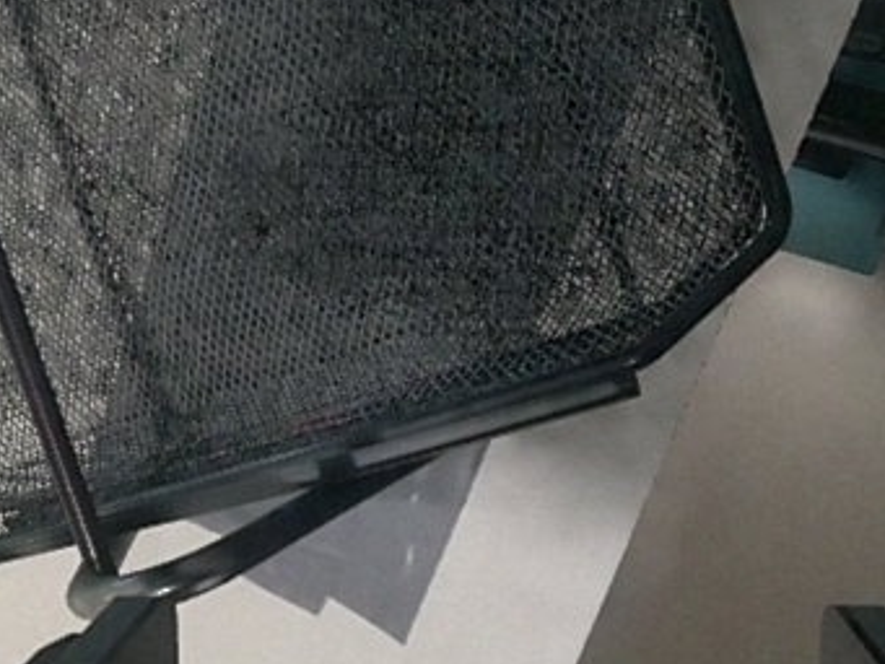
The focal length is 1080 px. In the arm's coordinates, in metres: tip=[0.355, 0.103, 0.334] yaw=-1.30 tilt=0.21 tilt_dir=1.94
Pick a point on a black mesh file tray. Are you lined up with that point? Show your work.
Black mesh file tray: pixel (89, 520)
Spot straight below the gripper: (654, 331)
Error right in the image: about -0.122 m
Error up in the image: about -0.020 m
Image right, in the arm's axes = (cos(yaw), sin(yaw)) = (cos(-1.30), sin(-1.30)) = (0.267, -0.964)
Image up, in the arm's axes = (-sin(yaw), cos(yaw)) = (0.964, 0.267)
Move = error right * image right + error up * image up = -0.122 * (0.267, -0.964) + (-0.020) * (0.964, 0.267) = (-0.052, 0.112) m
Target = tip + move = (0.355, 0.103) + (-0.052, 0.112) = (0.303, 0.215) m
Length of the move = sqrt((-0.052)^2 + 0.112^2) = 0.123 m
Lined up (within 0.02 m)? 0.123 >= 0.02, so no
